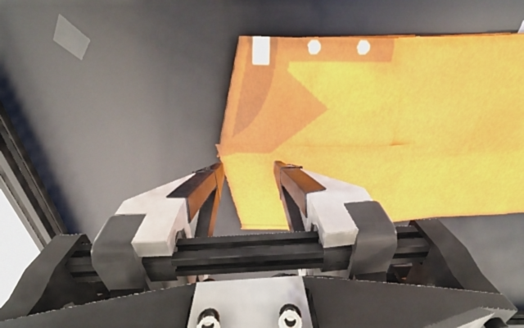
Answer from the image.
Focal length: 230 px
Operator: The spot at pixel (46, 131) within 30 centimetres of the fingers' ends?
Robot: Yes.
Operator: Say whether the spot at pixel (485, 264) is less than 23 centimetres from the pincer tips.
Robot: No.
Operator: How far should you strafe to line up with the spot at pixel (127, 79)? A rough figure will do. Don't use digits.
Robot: Nine centimetres to the left.
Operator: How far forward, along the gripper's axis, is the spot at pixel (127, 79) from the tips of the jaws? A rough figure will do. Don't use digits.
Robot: Five centimetres.
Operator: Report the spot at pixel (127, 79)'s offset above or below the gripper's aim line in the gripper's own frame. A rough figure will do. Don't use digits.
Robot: Five centimetres up.
